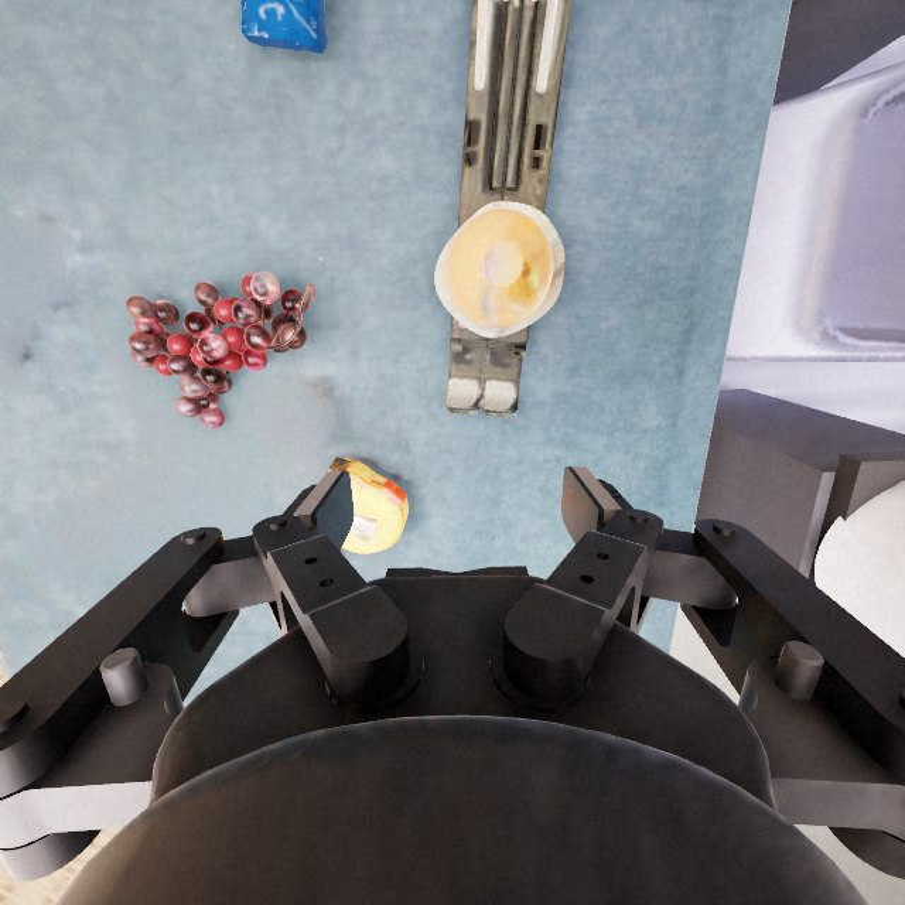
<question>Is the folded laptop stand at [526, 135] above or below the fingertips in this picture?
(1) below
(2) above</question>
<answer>2</answer>
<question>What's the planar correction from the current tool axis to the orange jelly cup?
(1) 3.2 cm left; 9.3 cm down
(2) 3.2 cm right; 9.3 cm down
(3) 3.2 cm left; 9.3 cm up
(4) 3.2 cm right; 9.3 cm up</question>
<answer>4</answer>
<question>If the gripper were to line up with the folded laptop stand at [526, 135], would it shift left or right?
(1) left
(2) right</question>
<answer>2</answer>
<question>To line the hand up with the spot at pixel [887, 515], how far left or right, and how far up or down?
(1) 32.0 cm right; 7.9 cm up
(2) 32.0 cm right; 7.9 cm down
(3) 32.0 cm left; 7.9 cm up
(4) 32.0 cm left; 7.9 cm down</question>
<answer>2</answer>
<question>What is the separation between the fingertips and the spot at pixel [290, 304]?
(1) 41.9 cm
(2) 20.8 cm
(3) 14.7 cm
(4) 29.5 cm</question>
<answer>2</answer>
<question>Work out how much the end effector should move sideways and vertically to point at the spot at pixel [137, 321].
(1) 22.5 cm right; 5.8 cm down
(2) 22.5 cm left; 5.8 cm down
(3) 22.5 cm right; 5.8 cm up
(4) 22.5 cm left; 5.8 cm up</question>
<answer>4</answer>
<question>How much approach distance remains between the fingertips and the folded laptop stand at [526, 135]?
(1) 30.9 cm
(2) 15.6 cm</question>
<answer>2</answer>
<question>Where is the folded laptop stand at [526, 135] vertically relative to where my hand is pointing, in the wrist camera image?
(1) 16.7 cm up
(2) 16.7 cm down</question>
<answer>1</answer>
